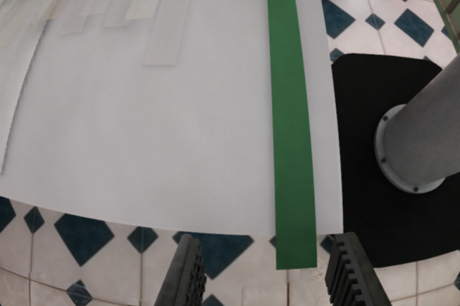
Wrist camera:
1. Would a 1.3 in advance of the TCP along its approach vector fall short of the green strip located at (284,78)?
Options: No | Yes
Yes
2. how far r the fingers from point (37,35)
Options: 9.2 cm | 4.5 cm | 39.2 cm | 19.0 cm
19.0 cm
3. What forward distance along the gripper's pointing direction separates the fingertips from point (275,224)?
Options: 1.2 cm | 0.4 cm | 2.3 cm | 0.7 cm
2.3 cm
